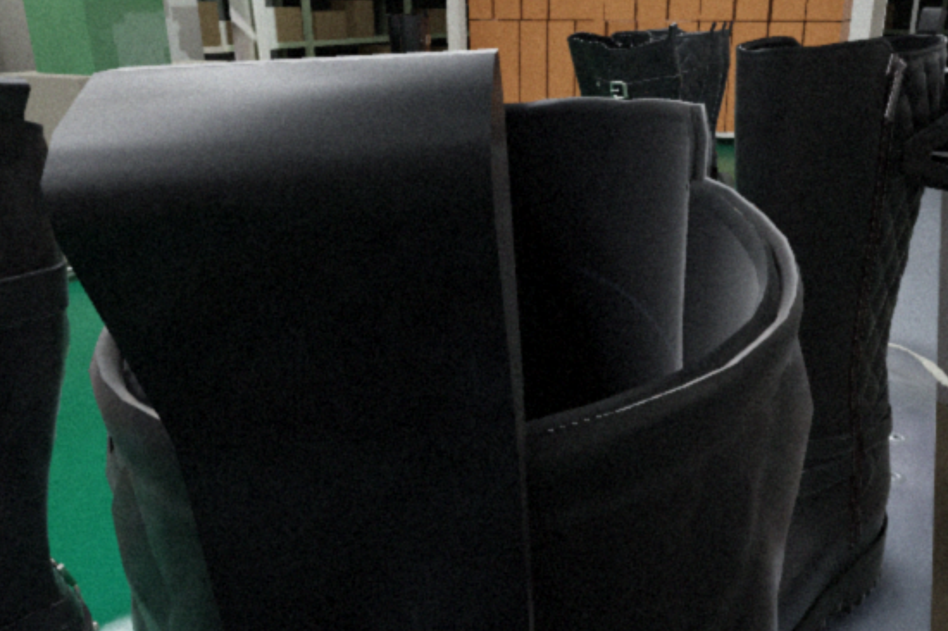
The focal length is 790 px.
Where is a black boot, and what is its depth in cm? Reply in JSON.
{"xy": [443, 580], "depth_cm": 2.7}
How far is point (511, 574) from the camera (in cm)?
2.7
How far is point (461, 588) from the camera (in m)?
0.027
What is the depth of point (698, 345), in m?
0.101
